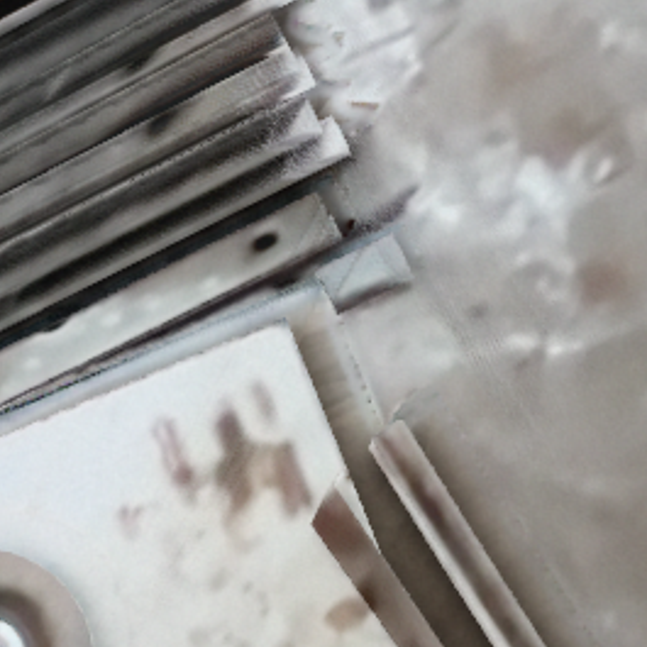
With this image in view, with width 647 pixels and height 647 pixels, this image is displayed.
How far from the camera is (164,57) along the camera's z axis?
146.6 cm

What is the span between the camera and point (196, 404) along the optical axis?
1.428m

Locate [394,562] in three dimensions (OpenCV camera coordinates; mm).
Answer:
(30, 102, 1425)

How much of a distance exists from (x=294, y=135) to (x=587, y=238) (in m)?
0.134

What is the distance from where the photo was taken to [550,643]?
4.639ft

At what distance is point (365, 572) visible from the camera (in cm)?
140.3

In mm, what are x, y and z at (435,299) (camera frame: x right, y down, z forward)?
(48, -10, 1451)

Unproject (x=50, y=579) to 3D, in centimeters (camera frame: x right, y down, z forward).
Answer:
(-11.5, 10.7, 140.3)

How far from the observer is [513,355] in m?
1.444

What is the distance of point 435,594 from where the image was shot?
55.96 inches

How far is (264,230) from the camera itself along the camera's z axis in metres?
1.454

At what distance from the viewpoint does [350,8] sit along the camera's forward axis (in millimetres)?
1484

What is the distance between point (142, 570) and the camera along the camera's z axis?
1412mm
